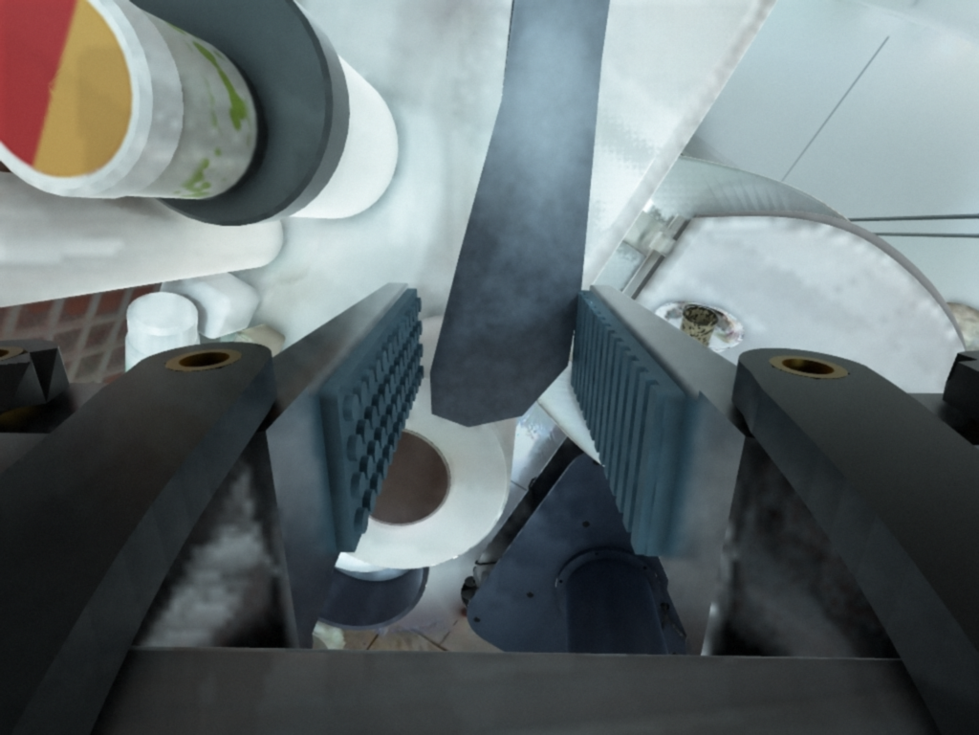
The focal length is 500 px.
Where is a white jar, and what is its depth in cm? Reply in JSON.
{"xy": [360, 177], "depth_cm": 24.5}
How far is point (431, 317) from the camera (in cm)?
30.6
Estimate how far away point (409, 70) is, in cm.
27.5
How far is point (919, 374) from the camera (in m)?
0.57
